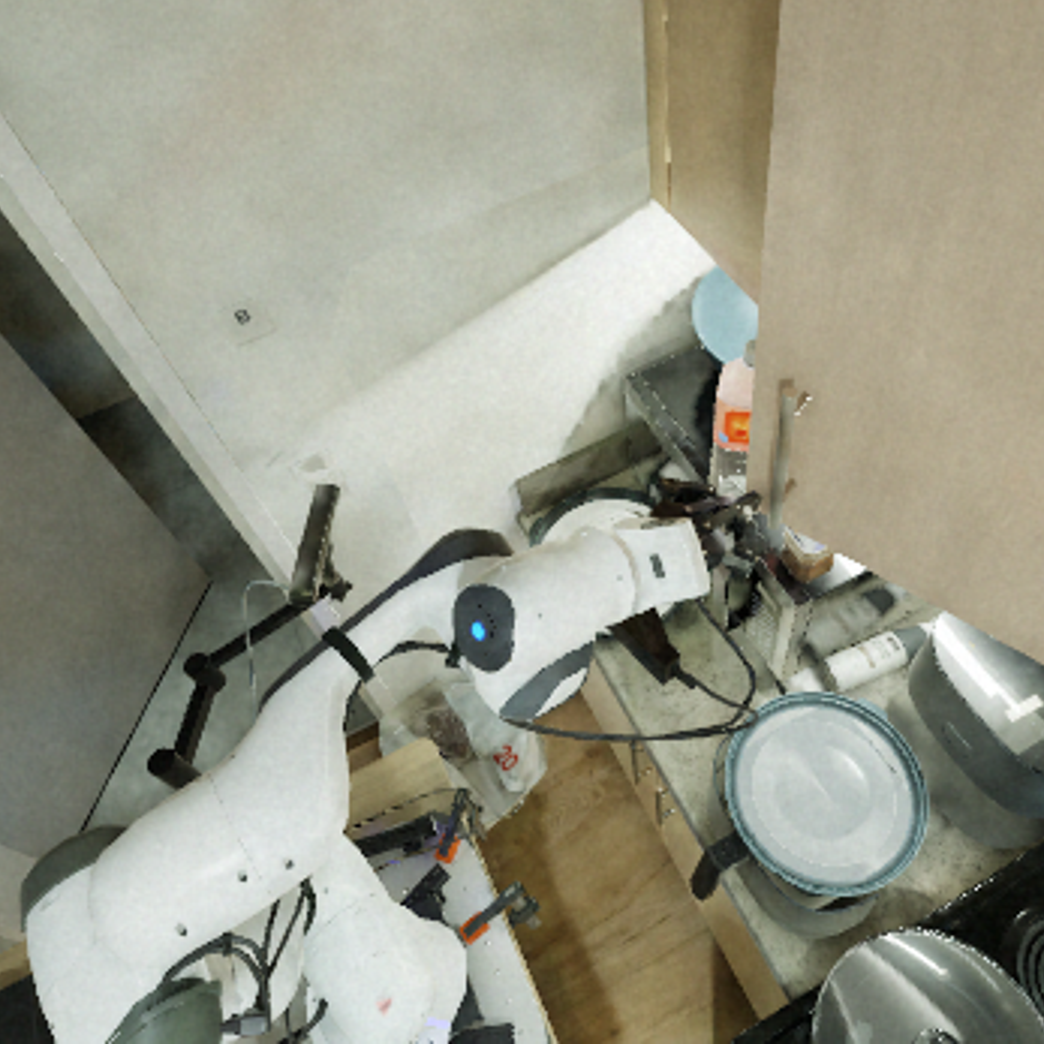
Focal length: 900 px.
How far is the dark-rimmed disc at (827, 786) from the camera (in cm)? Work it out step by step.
True span ≈ 25.9 cm
Opposite edges: (827, 692), (827, 896)
Span in pixels = 896 − 692 = 204 px
Distance = focal length × true span ÷ span in pixels = 900 × 25.9 ÷ 204 = 114.3 cm
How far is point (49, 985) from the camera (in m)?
0.662
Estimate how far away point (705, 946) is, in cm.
196.7
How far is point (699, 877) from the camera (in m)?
1.198
